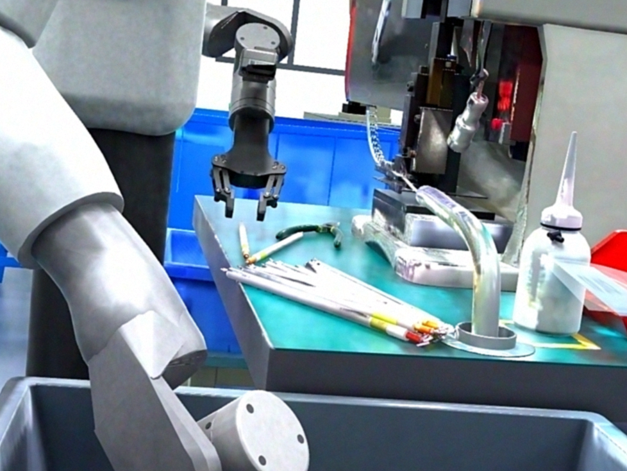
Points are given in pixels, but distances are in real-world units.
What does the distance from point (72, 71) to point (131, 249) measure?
1.093ft

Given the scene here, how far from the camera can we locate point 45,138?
57.2 cm

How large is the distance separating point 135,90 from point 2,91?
0.28 m

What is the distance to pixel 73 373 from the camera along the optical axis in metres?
0.93

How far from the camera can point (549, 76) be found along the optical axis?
37.30 inches

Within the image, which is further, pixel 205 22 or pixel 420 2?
pixel 205 22

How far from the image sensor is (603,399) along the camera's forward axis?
0.73 metres

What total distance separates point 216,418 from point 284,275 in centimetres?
35.3

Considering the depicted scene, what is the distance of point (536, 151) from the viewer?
3.149ft

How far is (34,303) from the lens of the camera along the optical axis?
0.94 m

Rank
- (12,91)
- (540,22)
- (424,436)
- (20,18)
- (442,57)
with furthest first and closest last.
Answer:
(442,57), (540,22), (424,436), (20,18), (12,91)

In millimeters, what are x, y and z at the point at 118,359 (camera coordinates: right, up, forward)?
(-108, -69, 530)

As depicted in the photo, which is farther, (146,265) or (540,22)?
(540,22)

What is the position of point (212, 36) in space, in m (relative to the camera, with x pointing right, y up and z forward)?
(-0.134, 0.263, 1.263)

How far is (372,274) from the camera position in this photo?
984mm

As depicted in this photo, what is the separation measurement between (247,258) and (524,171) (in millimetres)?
434

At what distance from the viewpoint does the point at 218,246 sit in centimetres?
105.8
